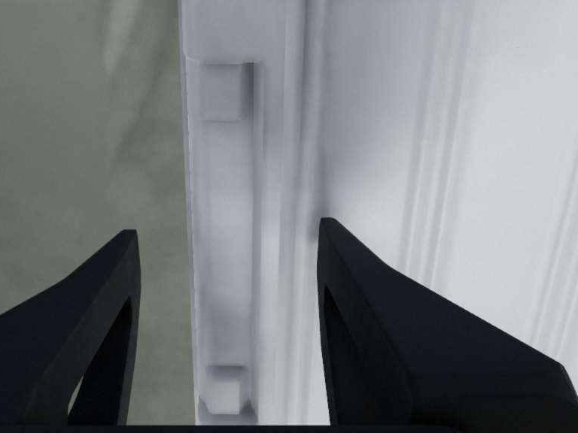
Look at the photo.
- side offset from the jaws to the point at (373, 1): Right 2.6 cm
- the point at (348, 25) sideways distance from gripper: Right 2.2 cm
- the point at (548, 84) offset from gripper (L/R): Right 6.1 cm
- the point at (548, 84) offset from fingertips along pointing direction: 0.6 cm
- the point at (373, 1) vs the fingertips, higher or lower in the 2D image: Higher
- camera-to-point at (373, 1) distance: 14.7 cm
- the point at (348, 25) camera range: 15.0 cm
